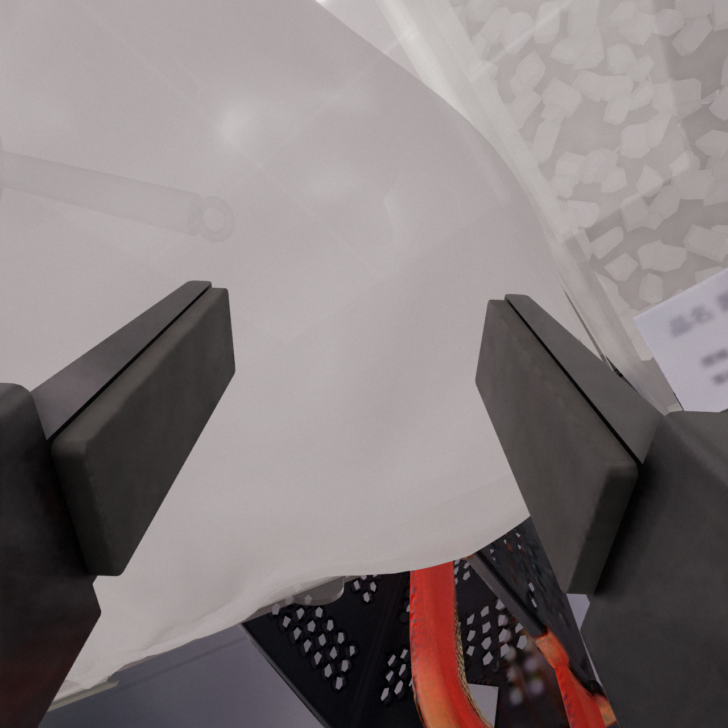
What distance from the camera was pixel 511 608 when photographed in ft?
1.499

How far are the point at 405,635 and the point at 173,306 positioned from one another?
944 mm

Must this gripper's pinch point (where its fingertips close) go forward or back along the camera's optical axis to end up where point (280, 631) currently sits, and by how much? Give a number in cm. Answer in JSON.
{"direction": "forward", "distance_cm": 67.6}

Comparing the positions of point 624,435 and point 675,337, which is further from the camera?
point 675,337

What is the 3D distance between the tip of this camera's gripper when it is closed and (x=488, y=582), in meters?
0.445

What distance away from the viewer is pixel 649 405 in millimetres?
51

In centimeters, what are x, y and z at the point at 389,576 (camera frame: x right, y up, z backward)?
(5.6, -46.8, -103.2)

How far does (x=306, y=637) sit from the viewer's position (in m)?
0.794

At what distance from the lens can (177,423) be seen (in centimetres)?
6.4

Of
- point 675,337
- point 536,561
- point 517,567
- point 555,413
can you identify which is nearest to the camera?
point 555,413

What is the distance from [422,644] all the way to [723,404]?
0.215 metres

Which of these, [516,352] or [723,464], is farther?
[516,352]

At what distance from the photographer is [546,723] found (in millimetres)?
528

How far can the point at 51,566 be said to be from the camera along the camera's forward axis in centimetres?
4.3

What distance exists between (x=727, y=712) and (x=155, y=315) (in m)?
0.074

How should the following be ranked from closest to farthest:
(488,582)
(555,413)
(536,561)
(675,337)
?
(555,413) → (675,337) → (488,582) → (536,561)

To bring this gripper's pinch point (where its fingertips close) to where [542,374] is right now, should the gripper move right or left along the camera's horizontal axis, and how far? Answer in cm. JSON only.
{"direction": "right", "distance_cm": 2.4}

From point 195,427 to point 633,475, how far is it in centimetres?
5.8

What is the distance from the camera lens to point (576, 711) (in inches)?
15.66

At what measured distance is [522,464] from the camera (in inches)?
2.51

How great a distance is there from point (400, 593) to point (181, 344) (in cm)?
106.3

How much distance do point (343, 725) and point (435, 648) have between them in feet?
2.068

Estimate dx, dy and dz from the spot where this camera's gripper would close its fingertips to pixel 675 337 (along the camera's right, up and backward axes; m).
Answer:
(0.093, 0.003, -0.049)

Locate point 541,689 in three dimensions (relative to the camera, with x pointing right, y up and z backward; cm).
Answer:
(21.5, -39.5, -56.8)

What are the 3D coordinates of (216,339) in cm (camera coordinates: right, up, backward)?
(-2.5, 0.4, -8.0)

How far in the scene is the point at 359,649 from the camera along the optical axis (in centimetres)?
85.6
